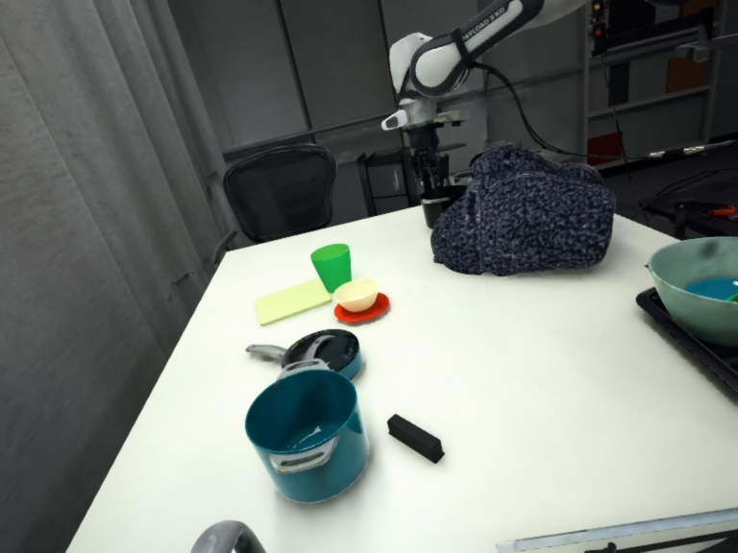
Query: So how far is the green cup @ 332,259 from the dark blue cloth @ 532,215, in millimetres? Number only.
Result: 354
Query: Guess how far the pale yellow rectangular slab @ 277,301 is from the lens. Measure in millimetres. Number only.
Result: 818
Query: Estimate the depth separation of the dark blue cloth @ 532,215 relative to the teal pot @ 307,404. Measure in millimetres. Number only.
Result: 194
Query: Work out how far the teal pot @ 307,404 is from pixel 247,442. Measure in millimetres. Number only.
Result: 94
Query: Is the green cup @ 332,259 more in the foreground than the small black bar @ 422,437? Answer yes or no.
Result: No
